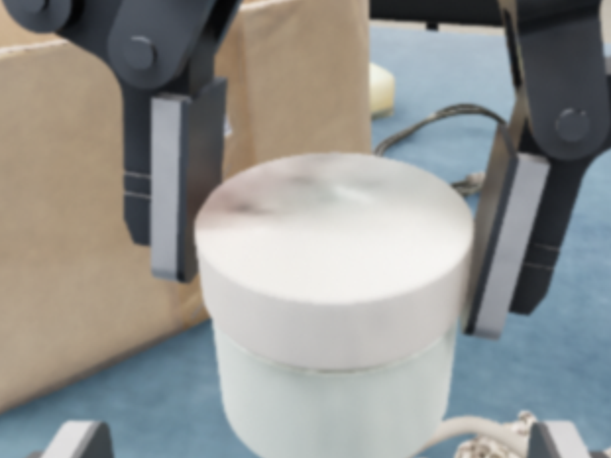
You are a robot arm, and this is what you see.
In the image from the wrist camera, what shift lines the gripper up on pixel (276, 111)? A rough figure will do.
left by 3 cm and up by 3 cm
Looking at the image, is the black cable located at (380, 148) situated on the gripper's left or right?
right
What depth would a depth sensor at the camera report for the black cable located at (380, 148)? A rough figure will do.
around 51 cm
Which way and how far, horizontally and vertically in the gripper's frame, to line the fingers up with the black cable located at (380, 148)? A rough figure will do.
right by 3 cm and down by 4 cm
